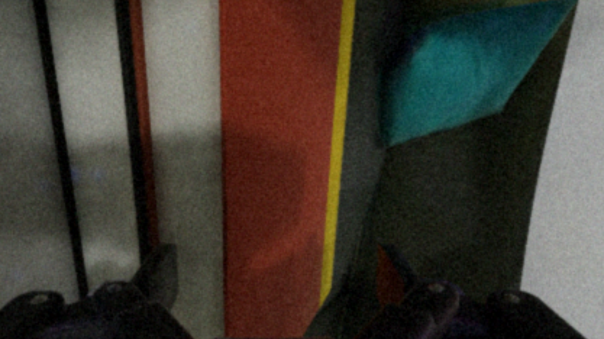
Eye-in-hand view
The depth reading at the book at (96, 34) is seventeen centimetres.
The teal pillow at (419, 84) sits seventy centimetres from the camera.
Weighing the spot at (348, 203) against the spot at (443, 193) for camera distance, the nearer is the spot at (348, 203).
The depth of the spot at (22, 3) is seventeen centimetres.
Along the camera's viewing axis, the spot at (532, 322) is eleven centimetres out.
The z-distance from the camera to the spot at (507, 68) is seventy-five centimetres.
